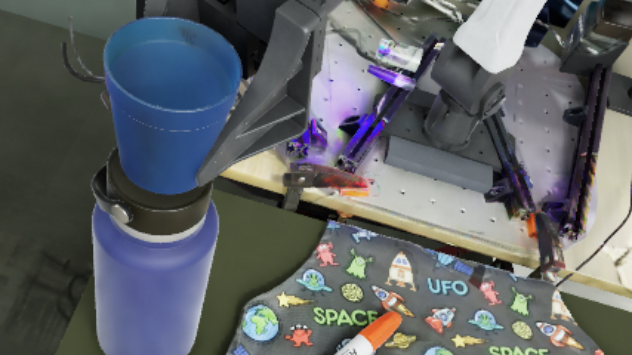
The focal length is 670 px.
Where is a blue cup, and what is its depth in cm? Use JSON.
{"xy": [187, 113], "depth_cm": 35.1}
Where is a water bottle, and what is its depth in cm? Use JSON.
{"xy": [159, 303], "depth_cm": 50.2}
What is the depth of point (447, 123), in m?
0.83
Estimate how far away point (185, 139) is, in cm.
37.2
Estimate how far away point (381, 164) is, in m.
0.85
